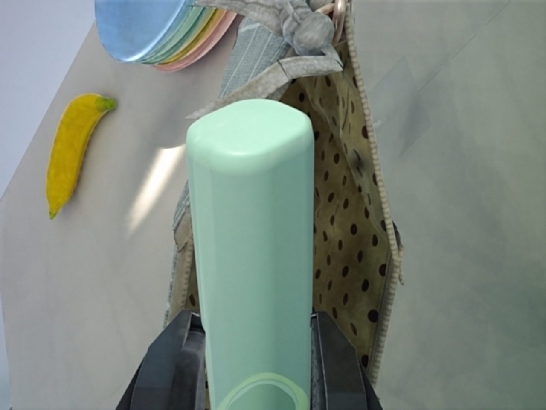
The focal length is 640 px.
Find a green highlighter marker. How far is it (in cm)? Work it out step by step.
Location: (238, 262)
Edge pixels: (194, 254), (312, 254)
Span in pixels = 312 - 194 = 118 px
True span: about 2.3 cm
Distance from the camera = focal length * true span / span in pixels = 640 * 2.3 / 118 = 12.5 cm
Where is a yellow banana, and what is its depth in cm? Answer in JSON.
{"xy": [64, 142], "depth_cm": 68.9}
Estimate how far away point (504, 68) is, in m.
0.32
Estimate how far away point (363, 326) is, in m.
0.17
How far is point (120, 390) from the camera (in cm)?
58.7
